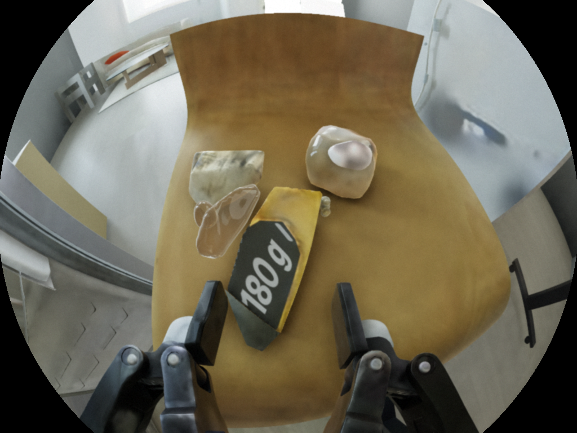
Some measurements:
distance camera to pixel (253, 387) = 3.7 inches
range pixel (338, 329) to pixel (160, 158) = 51.2 inches
estimated depth of pixel (137, 149) = 42.6 inches
farther-by pixel (160, 158) vs pixel (272, 281) = 35.8 inches
pixel (424, 259) distance to camera = 5.4 inches
depth of pixel (338, 329) = 3.1 inches
viewer distance to pixel (192, 268) = 5.2 inches
